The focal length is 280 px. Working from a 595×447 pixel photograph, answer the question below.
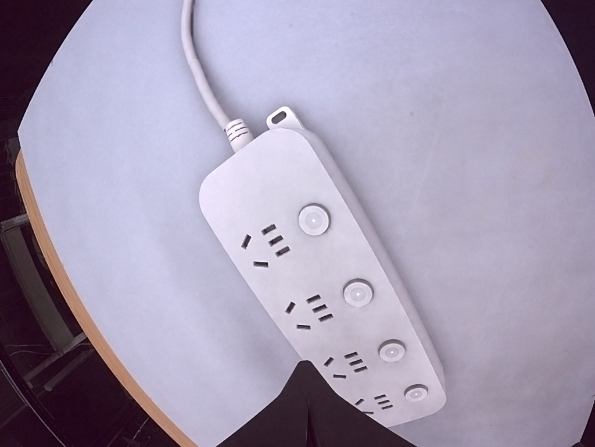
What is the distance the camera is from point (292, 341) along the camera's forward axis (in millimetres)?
148

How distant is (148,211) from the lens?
0.612 feet

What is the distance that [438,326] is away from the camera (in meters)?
0.157

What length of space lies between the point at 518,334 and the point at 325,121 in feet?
0.647

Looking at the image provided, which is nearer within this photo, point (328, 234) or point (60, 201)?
point (328, 234)

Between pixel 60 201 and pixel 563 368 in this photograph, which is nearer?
pixel 563 368

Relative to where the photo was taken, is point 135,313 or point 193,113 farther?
point 135,313

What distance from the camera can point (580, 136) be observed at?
101 millimetres

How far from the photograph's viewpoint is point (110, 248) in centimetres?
21.0

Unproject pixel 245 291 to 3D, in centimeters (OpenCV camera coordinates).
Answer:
(-3.5, 4.6, 18.3)

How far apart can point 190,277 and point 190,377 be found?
0.393 feet

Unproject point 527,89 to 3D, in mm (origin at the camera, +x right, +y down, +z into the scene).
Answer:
(131, -76, 106)

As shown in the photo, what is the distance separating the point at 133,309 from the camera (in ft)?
0.731

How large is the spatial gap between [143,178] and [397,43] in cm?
18.8

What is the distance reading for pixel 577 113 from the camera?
9.8 cm

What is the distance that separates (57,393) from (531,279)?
1858 mm

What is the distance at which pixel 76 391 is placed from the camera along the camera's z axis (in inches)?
40.35
